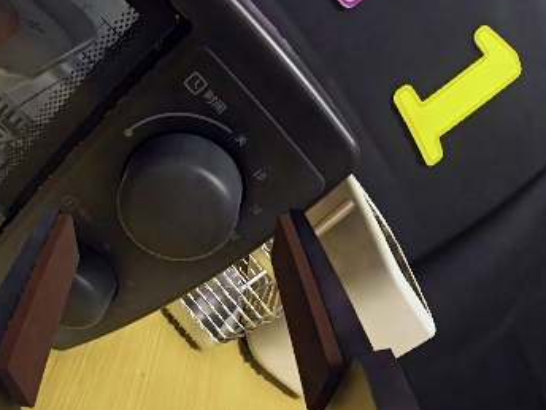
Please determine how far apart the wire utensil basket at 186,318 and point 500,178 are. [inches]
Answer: about 34.1 inches
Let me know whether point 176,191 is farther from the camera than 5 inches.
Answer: no
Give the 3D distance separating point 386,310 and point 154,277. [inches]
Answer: about 9.2 inches
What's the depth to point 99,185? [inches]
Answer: about 4.4 inches
